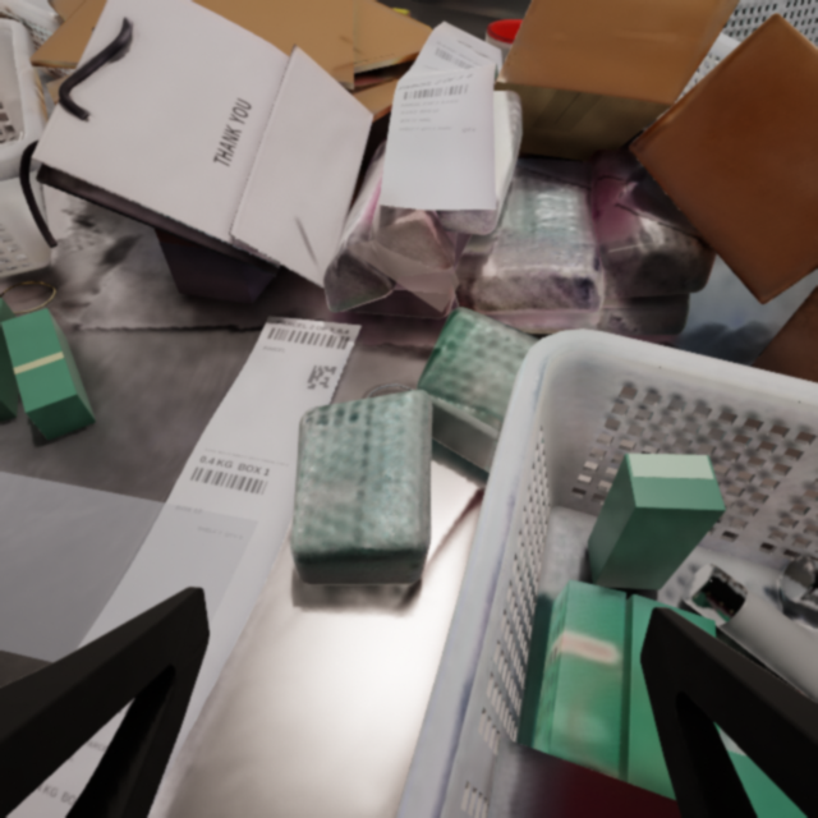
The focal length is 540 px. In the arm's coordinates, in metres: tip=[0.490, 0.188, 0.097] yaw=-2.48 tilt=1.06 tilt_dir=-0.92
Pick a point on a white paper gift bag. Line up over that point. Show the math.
White paper gift bag: at (211, 101)
Where the gripper would land: (402, 742)
Offset right in the image ≈ -0.164 m
Offset up in the image ≈ 0.370 m
Image right, in the arm's axes = (cos(yaw), sin(yaw)) = (cos(-2.48), sin(-2.48)) = (-0.789, -0.614)
Image up, in the arm's axes = (-sin(yaw), cos(yaw)) = (0.614, -0.789)
Move = offset right * image right + offset up * image up = -0.164 * (-0.789, -0.614) + 0.370 * (0.614, -0.789) = (0.357, -0.191) m
New position = tip + move = (0.490, 0.188) + (0.357, -0.191) = (0.847, -0.003) m
Distance to move = sqrt(0.357^2 + (-0.191)^2) = 0.405 m
Lined up before the move (within 0.02 m)? 0.405 >= 0.02, so no
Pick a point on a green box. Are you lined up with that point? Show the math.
Green box: at (642, 534)
Where the gripper would land: (402, 742)
Offset right in the image ≈ 0.105 m
Offset up in the image ≈ 0.081 m
Image right, in the arm's axes = (cos(yaw), sin(yaw)) = (cos(-2.48), sin(-2.48)) = (-0.789, -0.614)
Image up, in the arm's axes = (-sin(yaw), cos(yaw)) = (0.614, -0.789)
Move = offset right * image right + offset up * image up = 0.105 * (-0.789, -0.614) + 0.081 * (0.614, -0.789) = (-0.033, -0.128) m
New position = tip + move = (0.490, 0.188) + (-0.033, -0.128) = (0.457, 0.060) m
Distance to move = sqrt((-0.033)^2 + (-0.128)^2) = 0.132 m
Lined up (within 0.02 m)? 0.132 >= 0.02, so no
